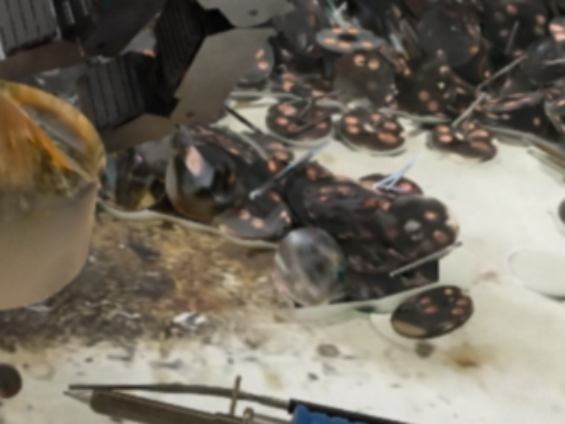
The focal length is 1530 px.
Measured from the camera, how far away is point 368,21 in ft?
2.041

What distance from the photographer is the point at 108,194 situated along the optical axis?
50.8cm

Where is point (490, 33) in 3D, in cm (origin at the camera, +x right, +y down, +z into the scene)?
(8.2, -7.1, 61.4)

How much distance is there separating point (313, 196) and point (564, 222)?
0.098m

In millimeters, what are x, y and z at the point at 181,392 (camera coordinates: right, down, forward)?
(-28, 50, 428)

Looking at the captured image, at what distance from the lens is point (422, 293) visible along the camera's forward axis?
495mm

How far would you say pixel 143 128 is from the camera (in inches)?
18.03

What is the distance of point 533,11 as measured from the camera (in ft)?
2.007

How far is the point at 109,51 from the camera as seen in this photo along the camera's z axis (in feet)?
1.543

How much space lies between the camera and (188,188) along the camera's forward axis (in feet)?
1.682

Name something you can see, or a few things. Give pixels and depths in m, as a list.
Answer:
- dark spotted disc [295,126]: 0.570 m

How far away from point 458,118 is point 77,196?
0.202 metres

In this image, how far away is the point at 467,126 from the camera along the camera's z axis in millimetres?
583
